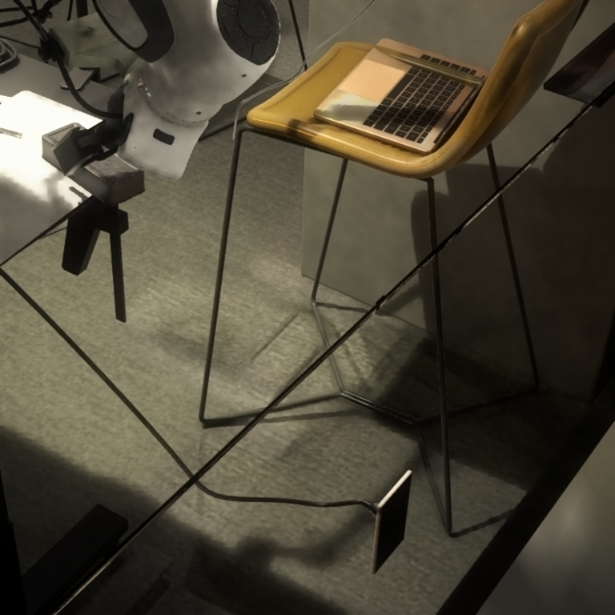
how far away is the yellow chair at (488, 108) from the open laptop at (381, 89) Answer: ~1.1 ft
Guess how far point (182, 606) is from the lens. Answer: It's 6.8 ft away.
Let me know the depth of the yellow chair at (488, 108). Answer: Roughly 5.6 ft from the viewpoint.
